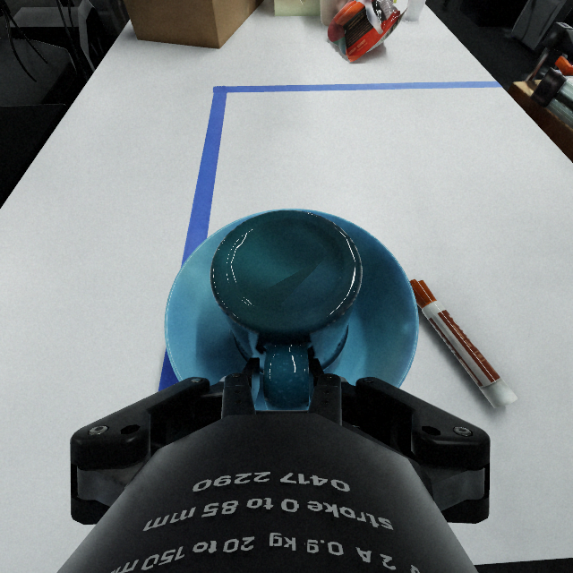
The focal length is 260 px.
distance from camera to the red snack bag near (354, 21) (m): 0.511
far object the dark green mug near (303, 292) vs the red brown marker near (487, 375): red brown marker
farther target (the point at (565, 503), the point at (414, 141)): point at (414, 141)
the point at (466, 177) depth (m): 0.352
